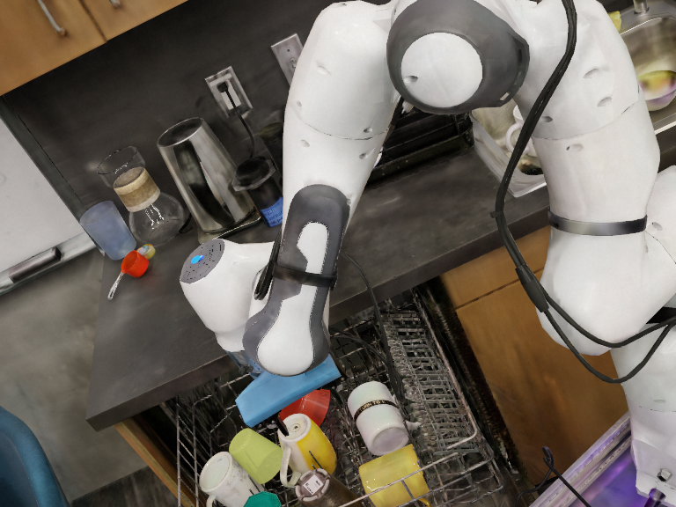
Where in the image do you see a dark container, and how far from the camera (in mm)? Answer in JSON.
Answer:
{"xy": [266, 203], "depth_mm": 1679}

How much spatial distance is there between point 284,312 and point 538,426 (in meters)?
1.048

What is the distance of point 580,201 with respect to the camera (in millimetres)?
765

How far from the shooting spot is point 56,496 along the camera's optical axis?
1519 mm

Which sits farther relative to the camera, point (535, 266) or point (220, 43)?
point (220, 43)

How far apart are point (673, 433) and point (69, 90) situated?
55.01 inches

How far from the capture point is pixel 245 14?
1730 mm

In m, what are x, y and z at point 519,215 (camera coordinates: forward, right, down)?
(1.405, 0.322, -0.068)

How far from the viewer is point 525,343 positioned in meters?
1.594

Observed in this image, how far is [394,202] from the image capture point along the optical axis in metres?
1.597

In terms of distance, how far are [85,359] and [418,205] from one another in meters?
1.251

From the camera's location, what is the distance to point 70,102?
1759 millimetres

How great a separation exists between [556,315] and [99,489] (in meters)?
2.188

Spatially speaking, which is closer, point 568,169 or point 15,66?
point 568,169

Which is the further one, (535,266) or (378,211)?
(378,211)

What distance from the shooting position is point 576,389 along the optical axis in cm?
169.4

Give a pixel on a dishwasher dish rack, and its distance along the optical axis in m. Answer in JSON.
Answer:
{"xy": [334, 428], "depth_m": 1.586}

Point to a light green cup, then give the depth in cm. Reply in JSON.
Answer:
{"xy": [253, 452], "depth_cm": 143.2}

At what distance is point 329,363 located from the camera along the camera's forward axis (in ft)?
3.312

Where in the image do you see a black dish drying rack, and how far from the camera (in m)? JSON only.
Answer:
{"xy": [453, 146], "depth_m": 1.610}

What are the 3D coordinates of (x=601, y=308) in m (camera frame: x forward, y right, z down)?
(0.781, 0.259, 0.054)
